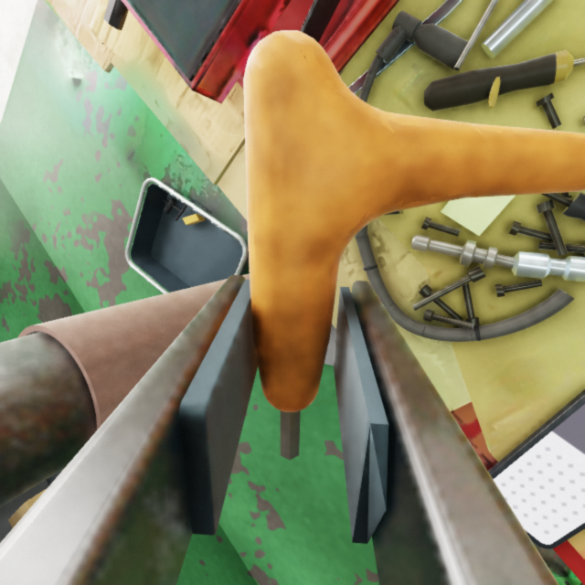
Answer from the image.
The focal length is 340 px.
Q: lateral offset of the black hose near (522,321) from the end effector's fingertips. Answer in inches. Tell me briefly.
A: Just about 7.1 inches to the right.
Q: Forward distance along the gripper's axis, fingertips to the black hose near (522,321) (inches)? Tell me briefly.
A: Estimated 7.6 inches.
Q: What lateral and vertical jog brings the TCP onto the line toward the black ignition boot near (426,37) (inches)? Answer in a sentence.
A: Move the gripper 3.7 inches to the right and 4.8 inches up.
